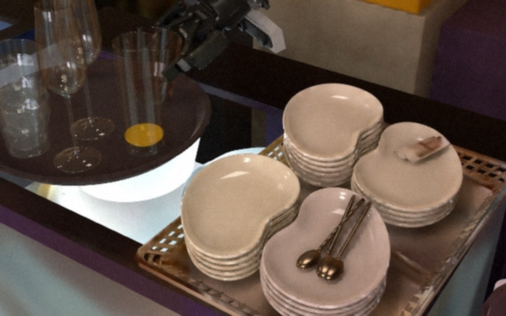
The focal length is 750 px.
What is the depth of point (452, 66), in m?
1.937
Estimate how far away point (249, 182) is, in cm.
93.2
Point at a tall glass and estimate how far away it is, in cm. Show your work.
Position in the image: (135, 96)
Edges: (134, 31), (144, 156)
Span in pixels = sqrt((144 - 134)**2 + (156 - 31)**2) = 125 px
Real span ~ 17.3 cm
Depth = focal length * real span / span in pixels = 750 * 17.3 / 125 = 103.8 cm
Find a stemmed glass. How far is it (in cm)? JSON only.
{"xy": [61, 19], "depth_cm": 90.8}
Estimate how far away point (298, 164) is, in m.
0.971
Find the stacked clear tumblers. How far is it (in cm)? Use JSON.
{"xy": [31, 126], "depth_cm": 101.7}
